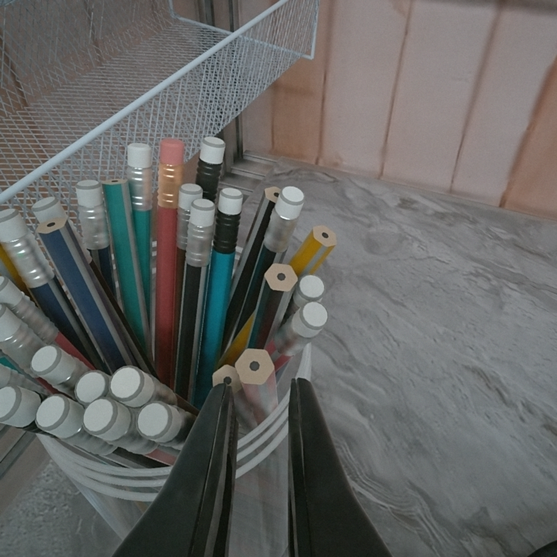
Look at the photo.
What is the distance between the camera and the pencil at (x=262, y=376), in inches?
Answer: That's 3.6 in.
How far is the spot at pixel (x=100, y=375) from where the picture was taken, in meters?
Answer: 0.093 m from the camera.
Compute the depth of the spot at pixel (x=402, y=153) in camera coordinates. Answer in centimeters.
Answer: The depth is 46.4 cm.
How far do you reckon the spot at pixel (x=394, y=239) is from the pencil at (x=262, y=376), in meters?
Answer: That's roughly 0.318 m.
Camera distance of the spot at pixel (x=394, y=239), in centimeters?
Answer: It's 38.8 cm away.
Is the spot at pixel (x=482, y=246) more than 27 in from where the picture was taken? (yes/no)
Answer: No
